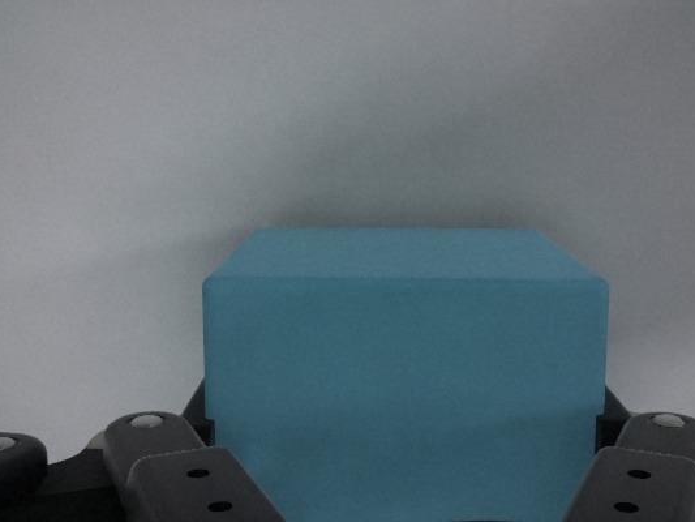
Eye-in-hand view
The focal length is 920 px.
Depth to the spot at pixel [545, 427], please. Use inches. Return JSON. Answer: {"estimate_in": 5.4}
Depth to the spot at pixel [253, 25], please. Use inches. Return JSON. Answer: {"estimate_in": 7.6}
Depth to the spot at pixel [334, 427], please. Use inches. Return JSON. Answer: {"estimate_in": 5.4}
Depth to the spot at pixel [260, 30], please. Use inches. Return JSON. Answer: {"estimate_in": 7.6}
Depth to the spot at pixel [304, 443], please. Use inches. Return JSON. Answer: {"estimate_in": 5.4}
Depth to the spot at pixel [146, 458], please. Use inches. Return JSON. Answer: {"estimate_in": 4.1}
